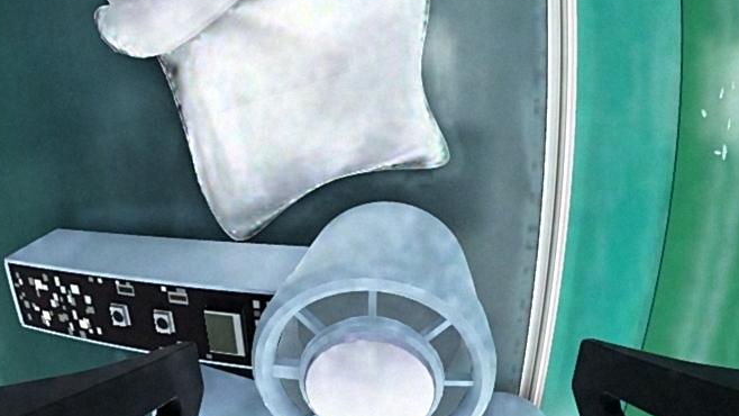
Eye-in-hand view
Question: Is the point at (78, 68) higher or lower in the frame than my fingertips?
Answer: Higher

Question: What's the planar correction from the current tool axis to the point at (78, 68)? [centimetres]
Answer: Left 11cm; up 7cm

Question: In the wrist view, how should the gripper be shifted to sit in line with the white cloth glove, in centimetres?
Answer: Left 2cm; up 8cm

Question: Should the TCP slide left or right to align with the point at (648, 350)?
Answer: Right

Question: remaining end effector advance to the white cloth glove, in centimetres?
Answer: Roughly 5cm

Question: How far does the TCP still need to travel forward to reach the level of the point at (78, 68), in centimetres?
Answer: Roughly 6cm

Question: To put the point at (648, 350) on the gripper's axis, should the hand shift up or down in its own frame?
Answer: Down

